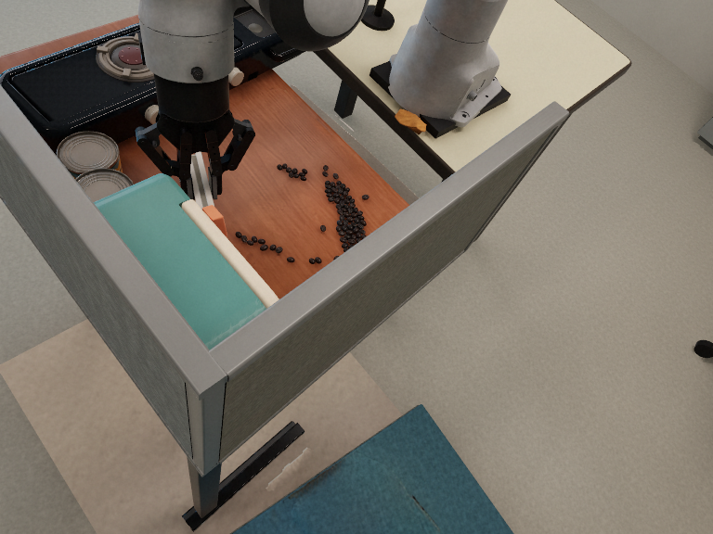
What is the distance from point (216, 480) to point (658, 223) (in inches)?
73.55

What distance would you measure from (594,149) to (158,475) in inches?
77.34

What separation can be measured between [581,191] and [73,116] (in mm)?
1813

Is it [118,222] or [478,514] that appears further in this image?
[478,514]

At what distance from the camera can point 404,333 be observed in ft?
4.962

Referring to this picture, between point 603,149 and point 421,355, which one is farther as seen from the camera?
point 603,149

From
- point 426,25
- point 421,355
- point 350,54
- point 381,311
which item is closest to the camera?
point 381,311

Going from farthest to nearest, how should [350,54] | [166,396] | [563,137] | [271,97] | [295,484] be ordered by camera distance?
[563,137] → [295,484] → [350,54] → [271,97] → [166,396]

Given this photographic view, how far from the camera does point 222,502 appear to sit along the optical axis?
1152mm

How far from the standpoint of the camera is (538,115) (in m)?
0.591

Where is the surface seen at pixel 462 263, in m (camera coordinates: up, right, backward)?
(0.010, 0.340, -1.694)

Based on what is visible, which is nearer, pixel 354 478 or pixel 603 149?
pixel 354 478

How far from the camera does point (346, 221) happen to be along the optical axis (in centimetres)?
74.9

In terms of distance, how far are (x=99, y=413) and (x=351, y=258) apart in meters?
1.035

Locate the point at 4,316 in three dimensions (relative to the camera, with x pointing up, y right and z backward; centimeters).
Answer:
(-12.0, -84.9, -127.8)

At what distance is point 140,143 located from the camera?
0.577 metres

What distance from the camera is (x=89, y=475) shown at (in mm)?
1146

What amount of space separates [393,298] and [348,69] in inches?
18.55

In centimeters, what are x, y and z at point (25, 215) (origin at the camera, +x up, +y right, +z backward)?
(5.8, -37.2, -59.6)

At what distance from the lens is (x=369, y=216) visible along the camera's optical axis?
0.769 m

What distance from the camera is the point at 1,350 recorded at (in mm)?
1237

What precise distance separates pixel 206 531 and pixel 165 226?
35.11 inches

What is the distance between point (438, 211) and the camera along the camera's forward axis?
0.480 metres
